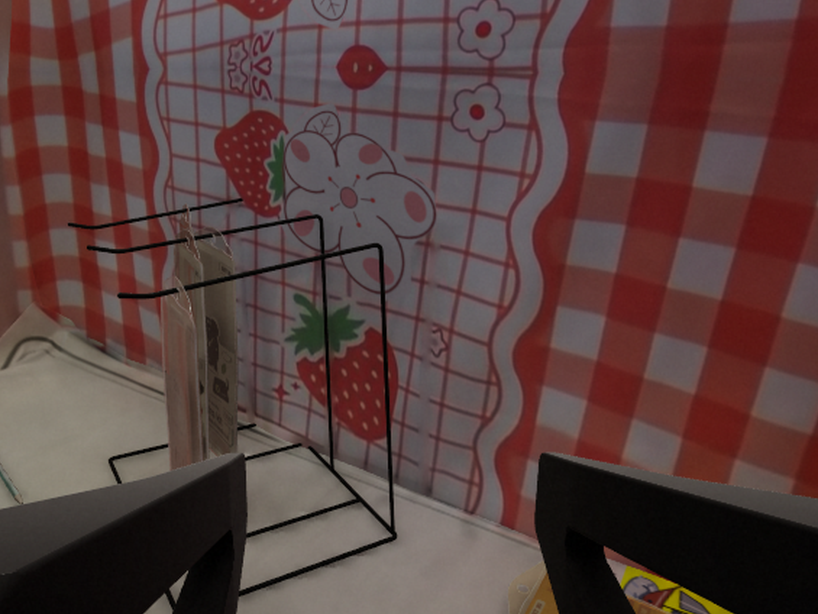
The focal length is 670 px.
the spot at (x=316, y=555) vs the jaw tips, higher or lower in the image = lower
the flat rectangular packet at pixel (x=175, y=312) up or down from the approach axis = down
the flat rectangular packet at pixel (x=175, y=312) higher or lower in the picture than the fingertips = higher
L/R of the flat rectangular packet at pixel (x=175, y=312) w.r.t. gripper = left
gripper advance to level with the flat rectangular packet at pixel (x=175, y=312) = 13.8 inches
